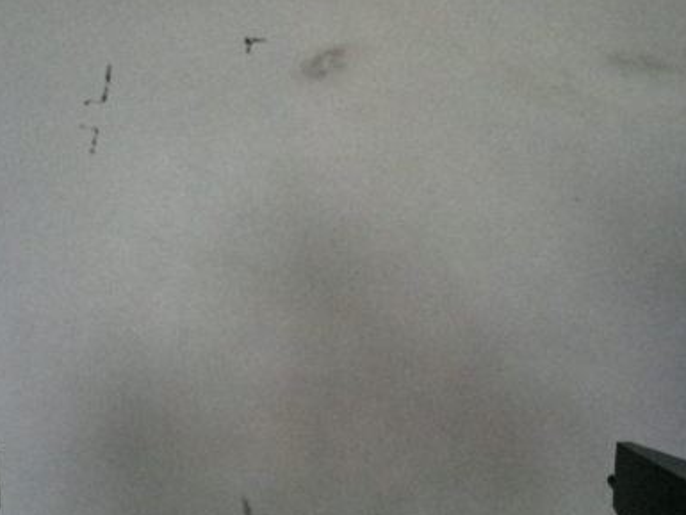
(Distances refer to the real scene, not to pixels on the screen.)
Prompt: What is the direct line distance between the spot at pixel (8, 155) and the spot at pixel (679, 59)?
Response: 37.8 cm.

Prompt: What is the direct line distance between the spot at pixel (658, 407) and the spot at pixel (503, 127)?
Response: 15.6 cm.

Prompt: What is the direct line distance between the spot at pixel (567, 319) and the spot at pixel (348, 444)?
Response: 10.8 cm.

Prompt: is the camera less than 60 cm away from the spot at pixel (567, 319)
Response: Yes.

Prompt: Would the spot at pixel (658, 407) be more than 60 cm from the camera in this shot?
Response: No.

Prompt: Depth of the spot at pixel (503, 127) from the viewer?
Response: 35.8 cm.

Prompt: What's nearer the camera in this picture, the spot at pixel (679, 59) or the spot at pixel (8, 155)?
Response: The spot at pixel (8, 155).

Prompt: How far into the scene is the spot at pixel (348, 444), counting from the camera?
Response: 25.1 cm.

